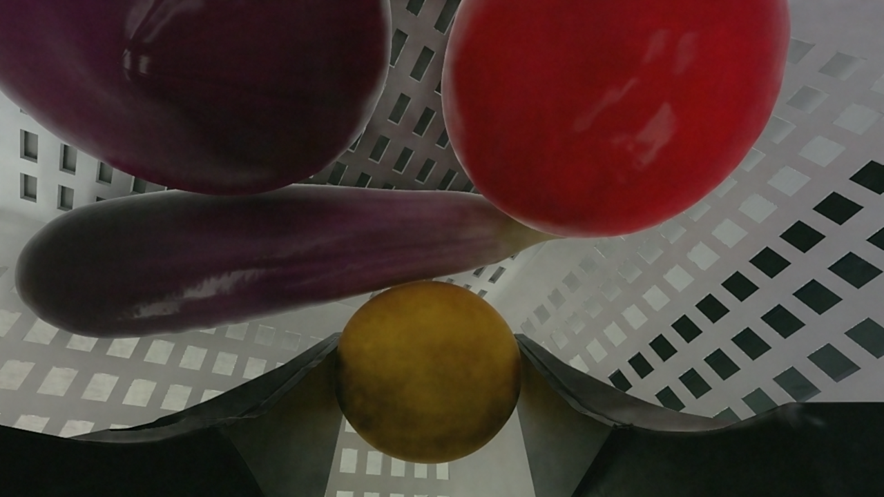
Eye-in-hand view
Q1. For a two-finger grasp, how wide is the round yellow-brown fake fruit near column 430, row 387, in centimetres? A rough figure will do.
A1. 6

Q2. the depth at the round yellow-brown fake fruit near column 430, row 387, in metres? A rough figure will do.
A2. 0.10

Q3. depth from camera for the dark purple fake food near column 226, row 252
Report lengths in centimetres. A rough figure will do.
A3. 10

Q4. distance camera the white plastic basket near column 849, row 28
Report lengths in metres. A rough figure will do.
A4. 0.11

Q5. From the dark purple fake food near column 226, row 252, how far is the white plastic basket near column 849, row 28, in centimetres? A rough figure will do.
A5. 19

